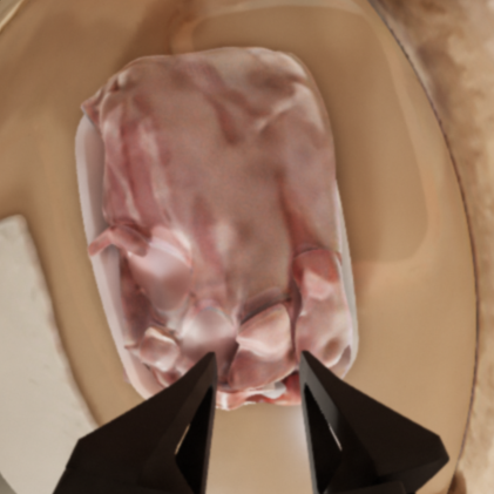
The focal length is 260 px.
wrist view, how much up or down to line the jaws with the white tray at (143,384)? Just 0.036 metres down.
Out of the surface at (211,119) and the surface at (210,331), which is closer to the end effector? It's the surface at (210,331).
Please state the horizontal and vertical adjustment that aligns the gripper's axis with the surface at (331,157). Approximately 0.036 metres to the right and 0.089 metres up.
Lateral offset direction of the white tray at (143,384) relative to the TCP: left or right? Going by the photo, left.
